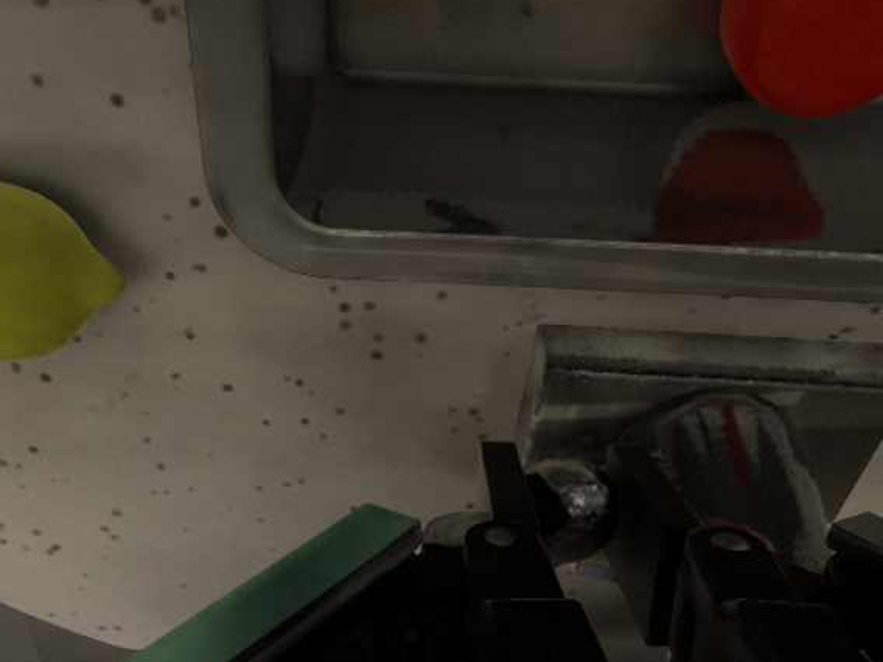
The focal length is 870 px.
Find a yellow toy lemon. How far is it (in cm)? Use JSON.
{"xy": [3, 277], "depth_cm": 17.8}
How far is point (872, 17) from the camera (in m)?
0.198
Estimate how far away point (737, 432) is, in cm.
19.8
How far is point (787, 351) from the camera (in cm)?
21.8
